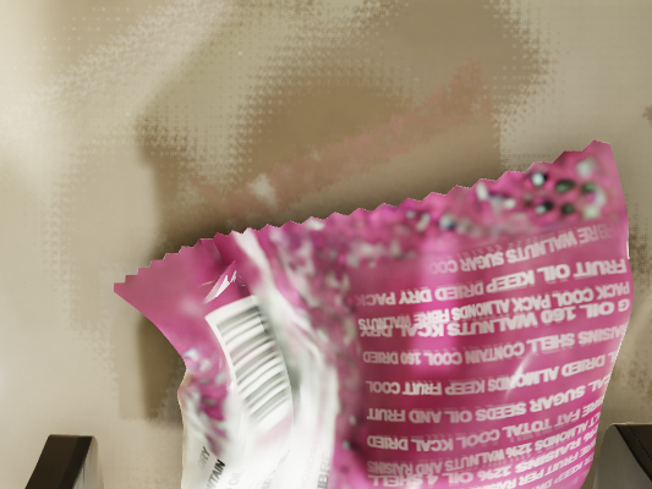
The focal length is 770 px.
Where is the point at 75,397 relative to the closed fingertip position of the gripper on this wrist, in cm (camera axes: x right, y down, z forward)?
(-4.7, -0.7, 0.3)

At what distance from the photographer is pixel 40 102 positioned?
0.115 m

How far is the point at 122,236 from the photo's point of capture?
122 millimetres

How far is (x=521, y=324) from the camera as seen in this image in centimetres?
9.3

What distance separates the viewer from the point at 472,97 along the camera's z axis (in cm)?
11.5

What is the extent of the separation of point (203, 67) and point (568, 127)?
55 mm

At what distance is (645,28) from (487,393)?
0.058 metres

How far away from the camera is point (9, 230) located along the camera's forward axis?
0.122m

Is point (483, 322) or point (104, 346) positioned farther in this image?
point (104, 346)

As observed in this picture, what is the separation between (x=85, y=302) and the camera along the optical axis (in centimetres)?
12.6

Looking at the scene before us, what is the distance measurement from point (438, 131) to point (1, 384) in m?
0.085

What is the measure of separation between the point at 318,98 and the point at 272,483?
0.192 feet

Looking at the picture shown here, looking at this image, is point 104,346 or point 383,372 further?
point 104,346

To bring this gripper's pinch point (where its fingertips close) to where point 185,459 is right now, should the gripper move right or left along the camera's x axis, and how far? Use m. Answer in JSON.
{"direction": "left", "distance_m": 0.025}

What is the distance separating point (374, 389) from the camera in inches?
4.02

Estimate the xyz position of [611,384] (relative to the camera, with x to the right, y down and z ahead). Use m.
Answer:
(0.048, 0.024, 0.132)

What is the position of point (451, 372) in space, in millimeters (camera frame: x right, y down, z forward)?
(16, 16, 97)

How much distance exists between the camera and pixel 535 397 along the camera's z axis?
9.5 cm

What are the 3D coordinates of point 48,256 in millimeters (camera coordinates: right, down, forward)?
(-45, 2, 123)

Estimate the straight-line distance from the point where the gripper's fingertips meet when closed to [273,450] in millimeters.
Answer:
21

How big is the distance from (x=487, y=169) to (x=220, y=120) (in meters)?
0.041

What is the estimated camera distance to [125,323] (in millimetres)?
128
